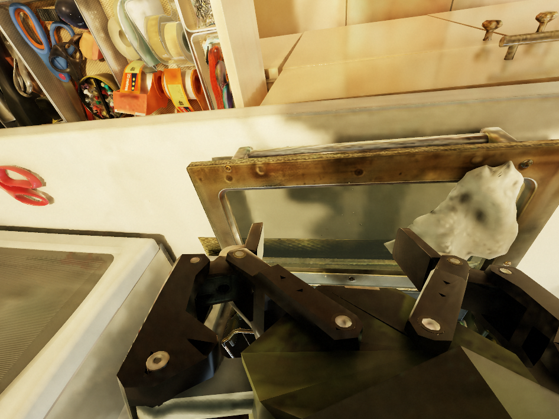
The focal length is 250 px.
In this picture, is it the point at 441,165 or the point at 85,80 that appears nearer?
the point at 441,165

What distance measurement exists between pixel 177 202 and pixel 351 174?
269 millimetres

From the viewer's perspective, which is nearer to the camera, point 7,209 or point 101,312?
point 101,312

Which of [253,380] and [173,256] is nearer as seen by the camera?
[253,380]

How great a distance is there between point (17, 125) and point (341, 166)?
69.3cm

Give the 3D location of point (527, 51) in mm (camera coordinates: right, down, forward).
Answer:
(343, -219, 339)

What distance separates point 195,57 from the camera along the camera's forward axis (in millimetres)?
390

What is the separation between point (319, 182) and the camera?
24.2cm

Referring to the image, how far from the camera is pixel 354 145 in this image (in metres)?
0.256

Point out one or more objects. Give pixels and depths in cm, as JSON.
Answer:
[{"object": "blue scissors", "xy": [19, 7], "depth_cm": 40.3}, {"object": "crumpled white cloth", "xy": [489, 208], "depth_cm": 21.0}]

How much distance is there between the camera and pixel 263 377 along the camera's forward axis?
0.063 meters

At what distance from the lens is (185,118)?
0.996 ft

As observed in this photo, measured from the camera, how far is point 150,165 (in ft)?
1.116

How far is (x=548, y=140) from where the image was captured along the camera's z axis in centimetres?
19.3

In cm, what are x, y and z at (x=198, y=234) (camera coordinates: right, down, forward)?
(-13.7, 4.2, 42.1)

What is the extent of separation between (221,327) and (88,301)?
0.563 ft

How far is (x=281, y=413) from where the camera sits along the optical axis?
5.2 cm

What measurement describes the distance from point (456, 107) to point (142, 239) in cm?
45.4
